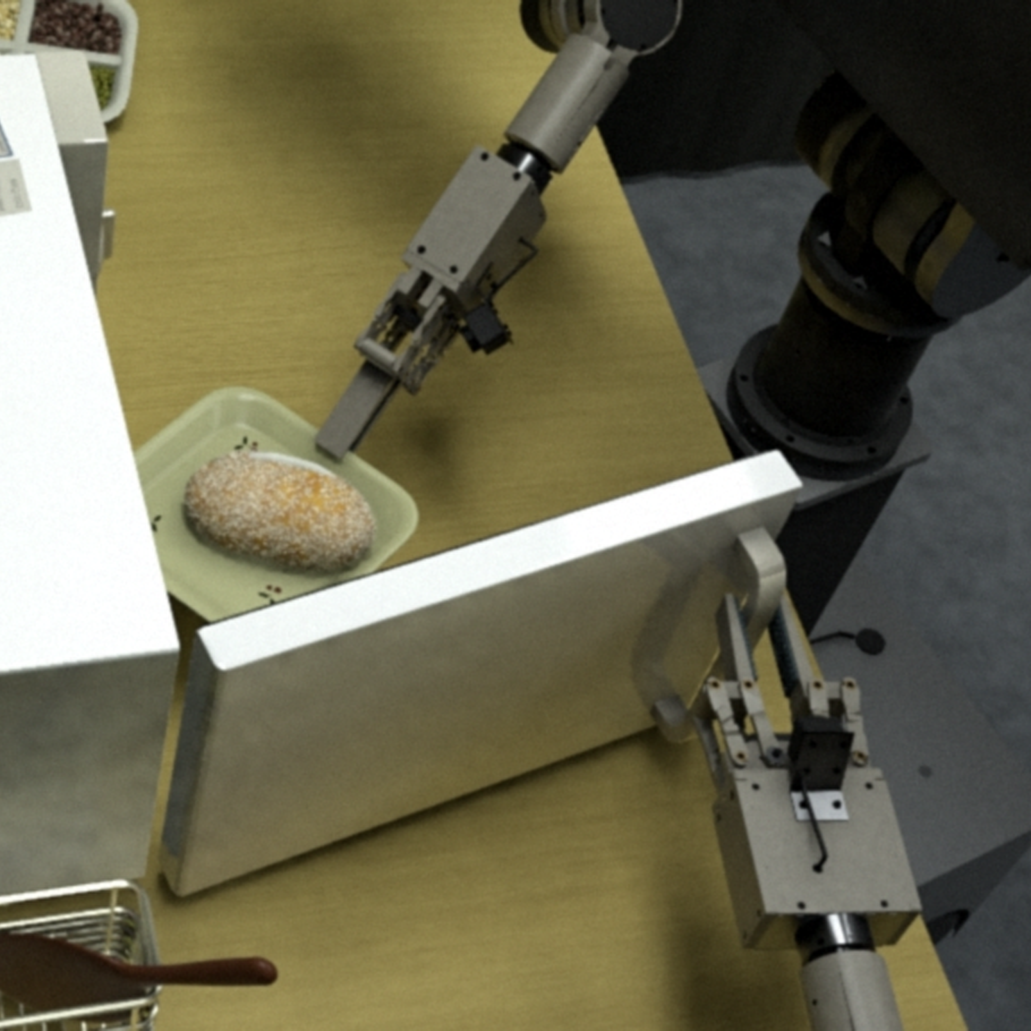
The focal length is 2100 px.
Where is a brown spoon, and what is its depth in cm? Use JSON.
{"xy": [36, 956], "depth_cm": 106.9}
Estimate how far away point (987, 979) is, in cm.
209.8
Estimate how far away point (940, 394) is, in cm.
258.4
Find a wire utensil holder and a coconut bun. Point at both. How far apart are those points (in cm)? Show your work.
Wire utensil holder: pixel (135, 929), depth ≈ 110.8 cm
Coconut bun: pixel (310, 528), depth ≈ 119.0 cm
Difference across the image ≈ 22.9 cm
Depth difference = 119.0 − 110.8 = 8.2 cm
Straight-line distance = √(difference across the image² + depth difference²) = √(22.9² + 8.2²) = 24.3 cm
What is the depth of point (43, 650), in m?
0.973
